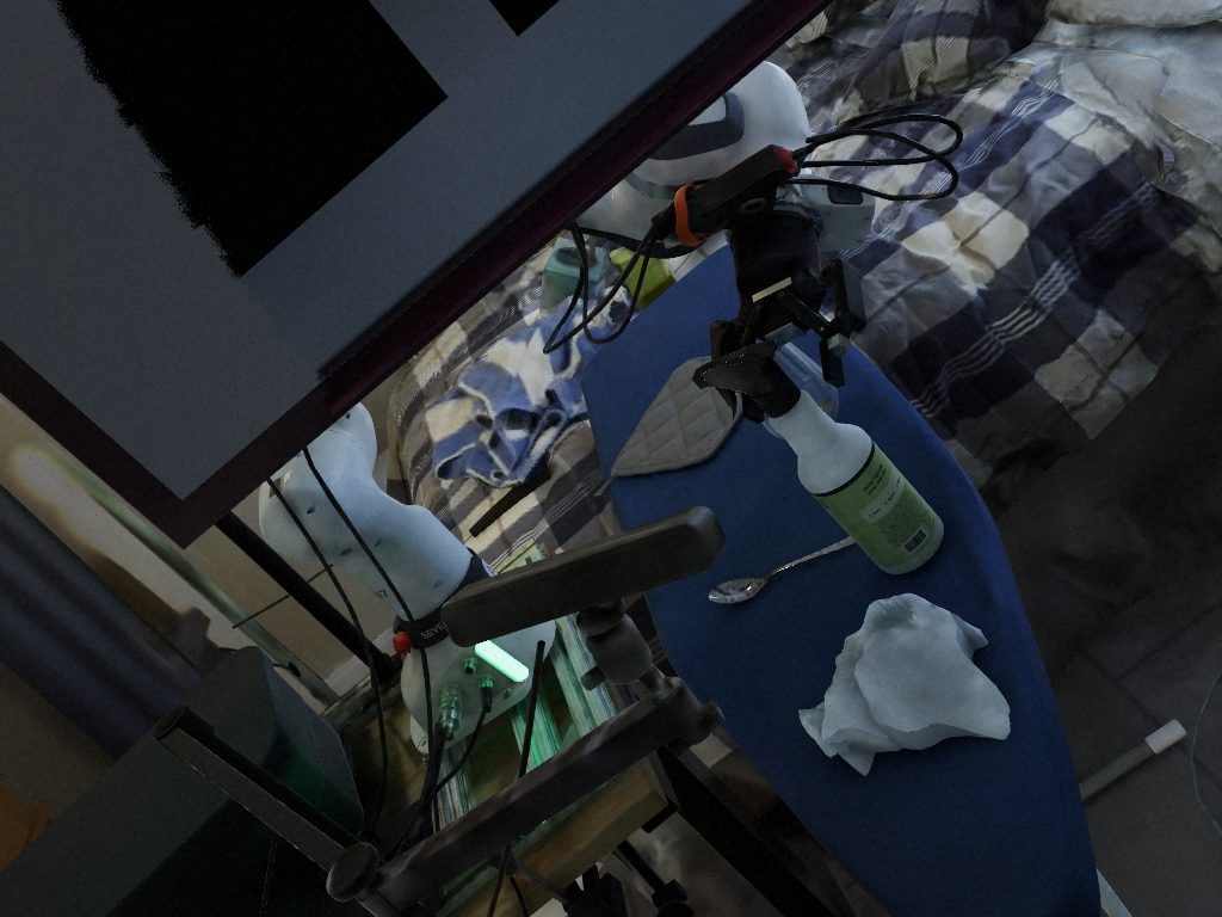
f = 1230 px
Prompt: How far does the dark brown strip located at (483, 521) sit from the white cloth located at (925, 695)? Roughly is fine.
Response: roughly 133 centimetres

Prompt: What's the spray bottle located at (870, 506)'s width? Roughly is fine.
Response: roughly 7 centimetres

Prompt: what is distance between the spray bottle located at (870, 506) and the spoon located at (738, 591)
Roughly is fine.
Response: roughly 23 centimetres

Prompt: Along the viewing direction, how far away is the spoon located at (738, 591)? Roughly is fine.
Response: roughly 120 centimetres

